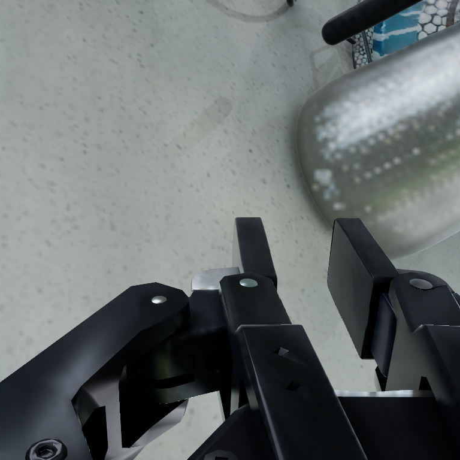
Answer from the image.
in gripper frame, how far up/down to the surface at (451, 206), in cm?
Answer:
You'd move 7.9 centimeters down.
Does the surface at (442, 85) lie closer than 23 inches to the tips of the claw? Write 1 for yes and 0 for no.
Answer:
1
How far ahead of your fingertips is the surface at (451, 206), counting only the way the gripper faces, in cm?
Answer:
About 23.5 centimeters along the axis.
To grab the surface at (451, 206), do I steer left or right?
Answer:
right
